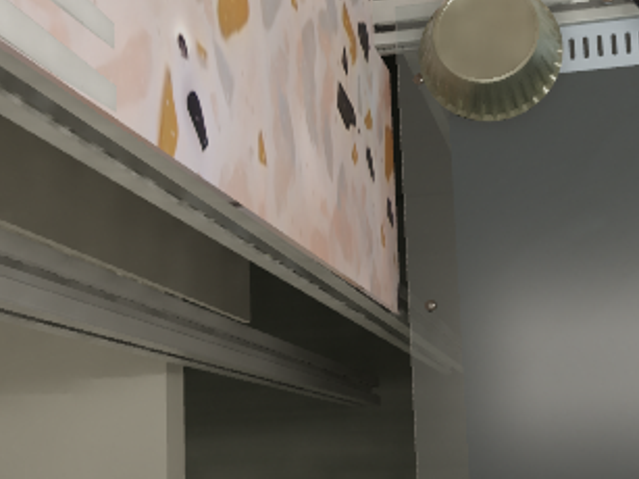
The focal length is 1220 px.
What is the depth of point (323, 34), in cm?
83.7
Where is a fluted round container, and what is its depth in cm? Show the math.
Position in the image: (469, 59)
Endpoints: (439, 102), (540, 1)
Apparent size = √((540 − 439)² + (102 − 1)²) = 143 px
Real size ≈ 11.3 cm
Distance from the camera = focal length × real size ÷ apparent size = 1220 × 11.3 ÷ 143 = 96.4 cm
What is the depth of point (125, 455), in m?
1.022
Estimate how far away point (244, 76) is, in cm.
64.0
